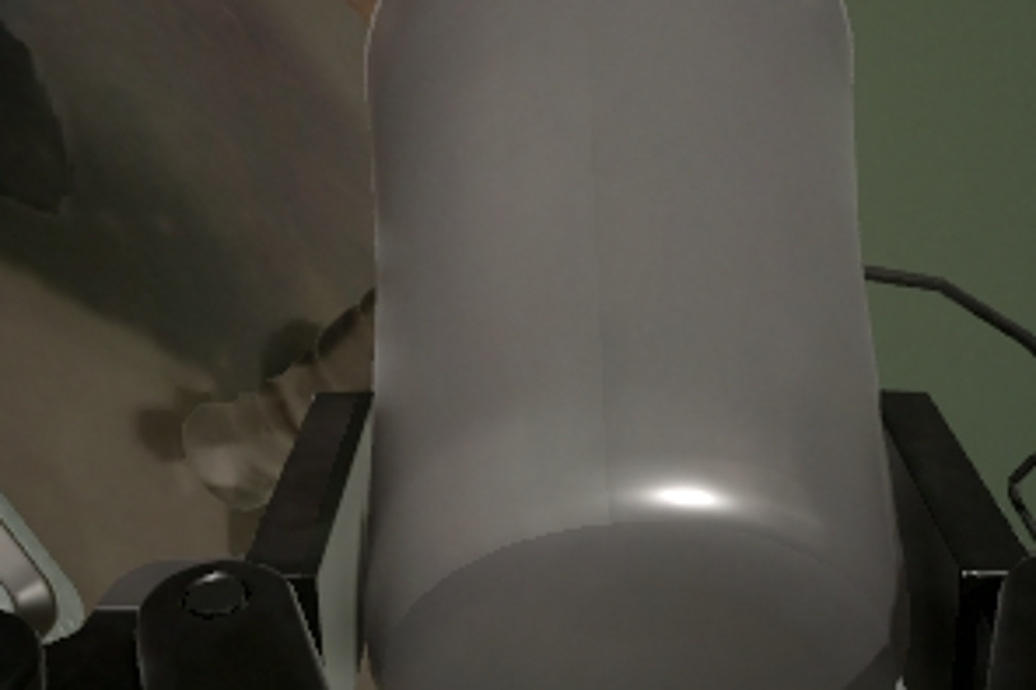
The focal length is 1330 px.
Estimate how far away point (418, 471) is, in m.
0.124
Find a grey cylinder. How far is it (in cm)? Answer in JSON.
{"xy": [582, 534], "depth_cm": 11.2}
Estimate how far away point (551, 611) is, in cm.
11.5
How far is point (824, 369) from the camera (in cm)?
13.0
